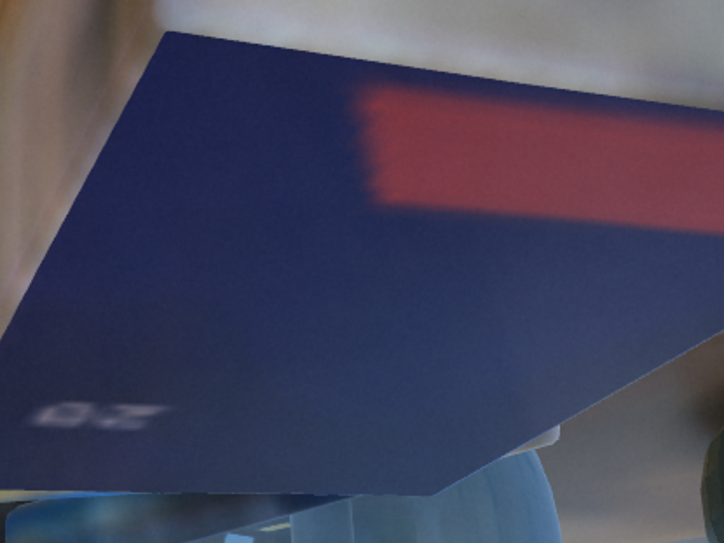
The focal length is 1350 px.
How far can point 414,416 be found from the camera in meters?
0.135

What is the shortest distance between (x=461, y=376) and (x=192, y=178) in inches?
1.94

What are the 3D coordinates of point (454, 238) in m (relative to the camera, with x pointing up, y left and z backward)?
(0.002, -0.006, -0.095)

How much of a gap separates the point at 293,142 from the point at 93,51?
0.042 feet

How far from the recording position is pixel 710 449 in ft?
0.757

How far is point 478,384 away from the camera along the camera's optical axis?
128 millimetres

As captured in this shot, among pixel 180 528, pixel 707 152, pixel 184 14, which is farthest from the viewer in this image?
pixel 180 528

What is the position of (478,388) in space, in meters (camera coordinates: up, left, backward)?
(-0.011, -0.011, -0.129)

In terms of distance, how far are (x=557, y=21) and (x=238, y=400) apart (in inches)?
2.27

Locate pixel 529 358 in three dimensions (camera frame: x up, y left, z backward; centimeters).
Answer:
(-0.8, -1.5, -12.2)

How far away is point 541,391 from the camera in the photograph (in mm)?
132

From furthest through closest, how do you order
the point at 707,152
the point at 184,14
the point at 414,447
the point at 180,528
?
the point at 180,528 > the point at 414,447 > the point at 707,152 > the point at 184,14

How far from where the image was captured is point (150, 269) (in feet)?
0.307

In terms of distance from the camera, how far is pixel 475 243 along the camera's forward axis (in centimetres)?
9.6

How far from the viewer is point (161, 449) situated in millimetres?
135

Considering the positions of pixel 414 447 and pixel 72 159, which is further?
pixel 414 447

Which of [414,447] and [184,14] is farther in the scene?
[414,447]

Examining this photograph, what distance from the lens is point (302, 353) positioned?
0.372 ft

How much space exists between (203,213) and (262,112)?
0.013m

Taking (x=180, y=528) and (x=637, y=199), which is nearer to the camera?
(x=637, y=199)

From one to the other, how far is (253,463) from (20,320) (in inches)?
1.95

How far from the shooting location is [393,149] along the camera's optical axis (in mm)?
81

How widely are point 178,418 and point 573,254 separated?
1.74 inches
